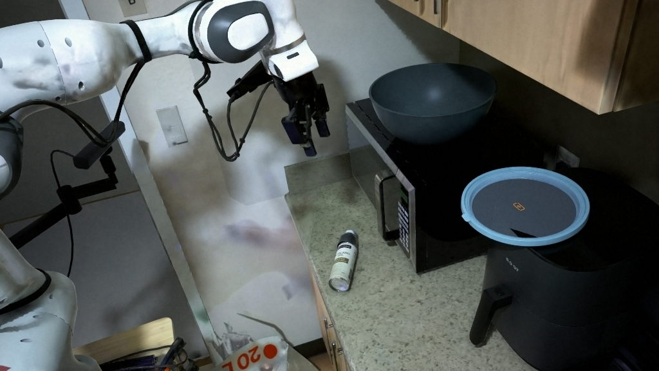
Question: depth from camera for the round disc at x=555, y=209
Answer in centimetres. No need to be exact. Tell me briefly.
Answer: 88 centimeters, roughly.

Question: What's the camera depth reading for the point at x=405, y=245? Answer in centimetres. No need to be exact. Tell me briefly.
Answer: 116 centimeters.

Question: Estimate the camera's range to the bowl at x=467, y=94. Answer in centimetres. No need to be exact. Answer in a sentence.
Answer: It's roughly 120 centimeters from the lens.

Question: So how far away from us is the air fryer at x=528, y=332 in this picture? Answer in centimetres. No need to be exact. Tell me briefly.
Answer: About 90 centimeters from the camera.

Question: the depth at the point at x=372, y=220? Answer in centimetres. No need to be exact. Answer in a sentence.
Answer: The camera is 138 centimeters from the point at x=372, y=220.

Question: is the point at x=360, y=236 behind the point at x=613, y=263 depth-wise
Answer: yes

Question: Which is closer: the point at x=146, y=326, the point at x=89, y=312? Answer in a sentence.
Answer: The point at x=146, y=326 is nearer the lens.

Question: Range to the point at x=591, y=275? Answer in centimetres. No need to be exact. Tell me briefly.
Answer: Maybe 77 centimeters.

